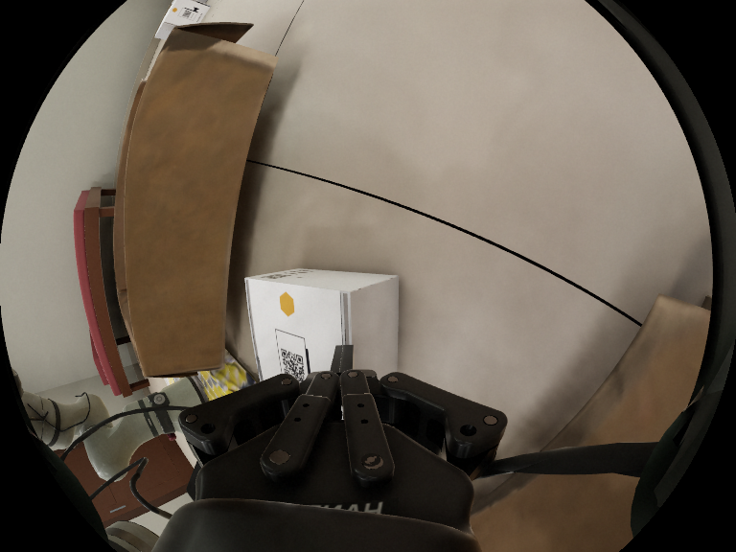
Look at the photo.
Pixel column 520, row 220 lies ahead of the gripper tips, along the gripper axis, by 1.5cm.
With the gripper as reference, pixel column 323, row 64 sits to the left.
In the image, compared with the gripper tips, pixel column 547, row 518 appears lower.
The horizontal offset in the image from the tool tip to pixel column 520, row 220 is 12.8cm to the right.
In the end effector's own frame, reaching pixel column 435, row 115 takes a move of 7.3cm to the right, 18.3cm up and 4.9cm forward.
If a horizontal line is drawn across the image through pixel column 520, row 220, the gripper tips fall below it.
